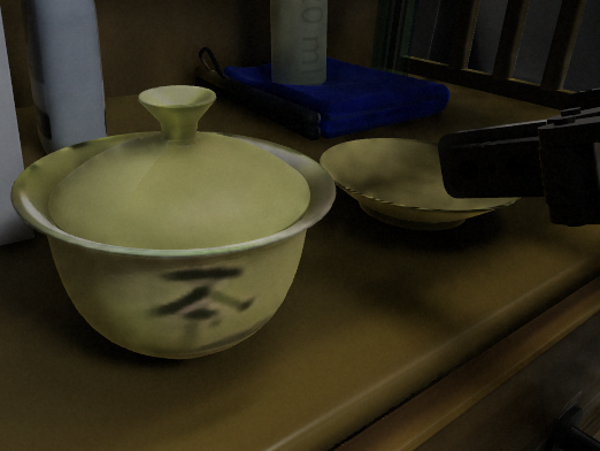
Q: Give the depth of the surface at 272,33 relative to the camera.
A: 45.1cm
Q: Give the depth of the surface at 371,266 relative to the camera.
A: 22.7cm
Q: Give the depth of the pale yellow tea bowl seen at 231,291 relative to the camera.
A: 13.9cm
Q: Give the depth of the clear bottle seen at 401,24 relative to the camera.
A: 49.3cm
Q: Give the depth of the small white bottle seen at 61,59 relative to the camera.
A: 27.8cm
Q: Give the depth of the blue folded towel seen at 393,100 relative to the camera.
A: 39.9cm
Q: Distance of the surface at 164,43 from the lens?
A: 44.8cm
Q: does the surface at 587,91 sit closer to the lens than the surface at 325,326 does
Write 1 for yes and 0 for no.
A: 0
